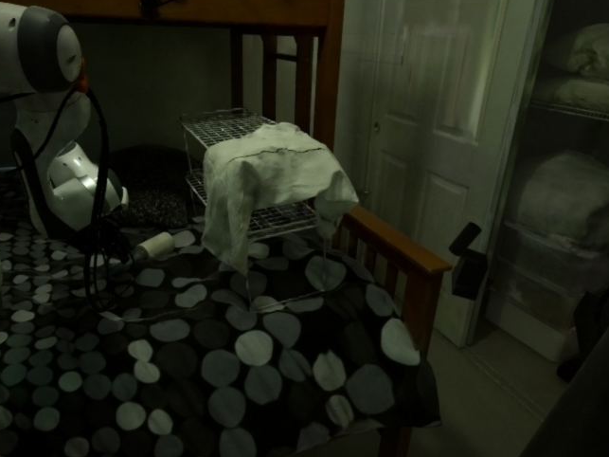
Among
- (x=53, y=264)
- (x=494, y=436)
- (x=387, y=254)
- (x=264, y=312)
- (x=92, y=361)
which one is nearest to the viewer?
(x=92, y=361)

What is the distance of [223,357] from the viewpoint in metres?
0.945

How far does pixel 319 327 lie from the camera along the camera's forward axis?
1.030 m

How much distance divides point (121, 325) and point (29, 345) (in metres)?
0.177

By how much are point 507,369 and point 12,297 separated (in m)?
2.002

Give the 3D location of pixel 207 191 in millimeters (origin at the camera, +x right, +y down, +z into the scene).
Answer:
(-229, -86, 1030)

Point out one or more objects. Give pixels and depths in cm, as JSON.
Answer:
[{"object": "black hanger", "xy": [147, 1], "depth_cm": 103.9}, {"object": "off-white cloth", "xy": [276, 180], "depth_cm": 97.0}, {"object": "lint roller", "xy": [152, 249], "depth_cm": 123.7}]

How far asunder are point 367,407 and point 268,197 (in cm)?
54.1

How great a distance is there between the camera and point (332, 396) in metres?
1.012

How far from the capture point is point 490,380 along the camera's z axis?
6.529 ft

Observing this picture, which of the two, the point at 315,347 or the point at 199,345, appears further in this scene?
the point at 315,347

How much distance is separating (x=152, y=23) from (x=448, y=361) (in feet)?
6.767

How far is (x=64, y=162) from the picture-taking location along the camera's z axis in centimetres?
87.7

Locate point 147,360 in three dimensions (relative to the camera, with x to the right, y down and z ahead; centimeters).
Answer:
(-33.1, 27.8, 90.8)

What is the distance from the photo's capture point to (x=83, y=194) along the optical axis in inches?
33.69

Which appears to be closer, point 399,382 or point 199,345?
point 199,345

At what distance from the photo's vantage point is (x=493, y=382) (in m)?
1.980

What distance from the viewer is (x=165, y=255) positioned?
1.268 m
